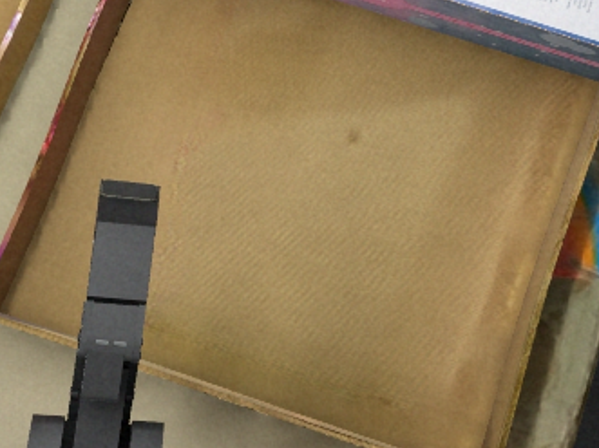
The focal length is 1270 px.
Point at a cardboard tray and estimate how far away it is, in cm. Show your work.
Location: (422, 212)
Opposite edges: (54, 112), (551, 273)
Span in the image = sqrt((551 - 54)^2 + (273 - 112)^2) = 522 px
Actual span ≈ 34.9 cm
Distance = focal length * actual span / span in the image = 1270 * 34.9 / 522 = 84.9 cm
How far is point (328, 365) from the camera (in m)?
0.841
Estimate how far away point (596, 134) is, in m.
0.834
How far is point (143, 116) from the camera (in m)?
0.869
